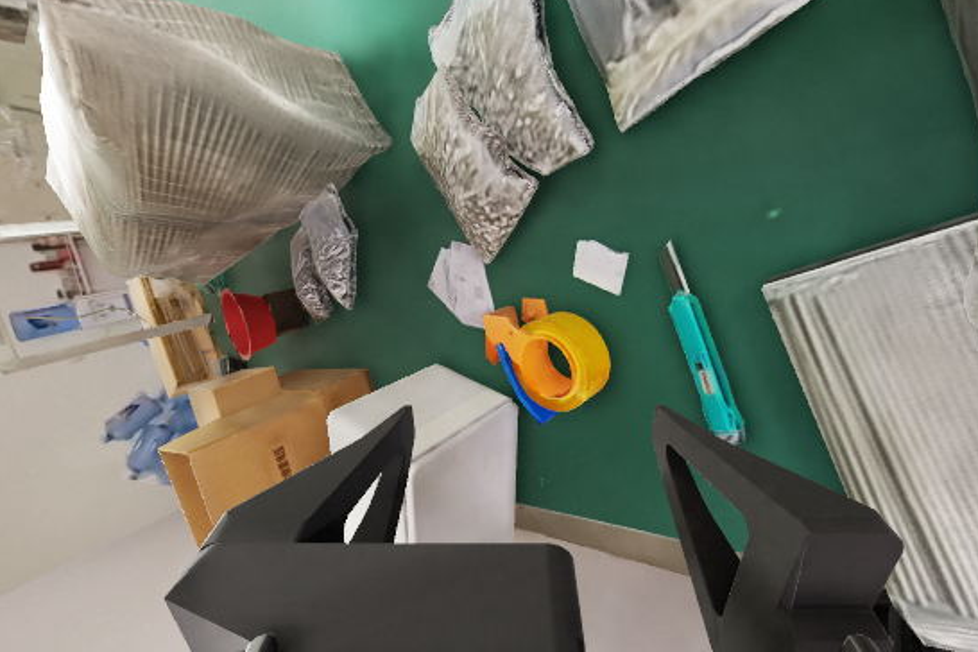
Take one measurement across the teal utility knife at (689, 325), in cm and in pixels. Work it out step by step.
Actual span: about 17.7 cm
Endpoints: (662, 250), (728, 429)
Span in pixels = sqrt((728 - 662)^2 + (429 - 250)^2) = 191 px
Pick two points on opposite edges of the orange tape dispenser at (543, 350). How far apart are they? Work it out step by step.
Actual span: about 11.4 cm
Endpoints: (509, 377), (585, 319)
Span in pixels = sqrt((585 - 509)^2 + (377 - 319)^2) = 96 px
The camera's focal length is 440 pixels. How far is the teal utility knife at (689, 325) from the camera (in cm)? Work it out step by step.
Depth = focal length * actual span / span in pixels = 440 * 17.7 / 191 = 40.8 cm
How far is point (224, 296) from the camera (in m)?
0.930
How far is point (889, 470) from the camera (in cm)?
32.2
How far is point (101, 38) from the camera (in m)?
0.466
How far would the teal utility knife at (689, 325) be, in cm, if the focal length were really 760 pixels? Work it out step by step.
Depth = focal length * actual span / span in pixels = 760 * 17.7 / 191 = 70.4 cm
